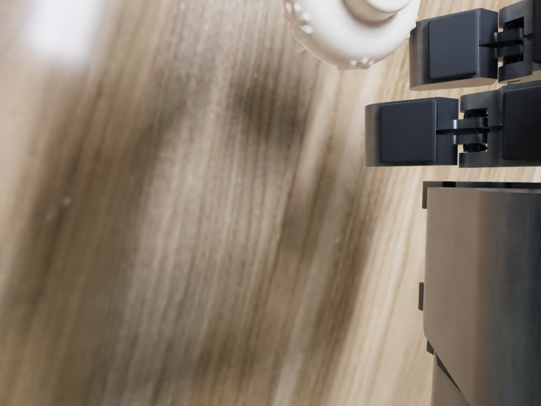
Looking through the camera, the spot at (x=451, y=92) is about 9.6 in away.
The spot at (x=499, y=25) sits 5.3 in from the camera.
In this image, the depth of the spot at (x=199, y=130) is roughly 7.1 in.
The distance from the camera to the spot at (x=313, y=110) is 8.0 in.
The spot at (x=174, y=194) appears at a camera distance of 7.1 in.
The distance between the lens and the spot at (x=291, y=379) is 9.0 in.
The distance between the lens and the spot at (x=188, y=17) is 6.7 in.
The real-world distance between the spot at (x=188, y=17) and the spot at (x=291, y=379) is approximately 7.9 in.
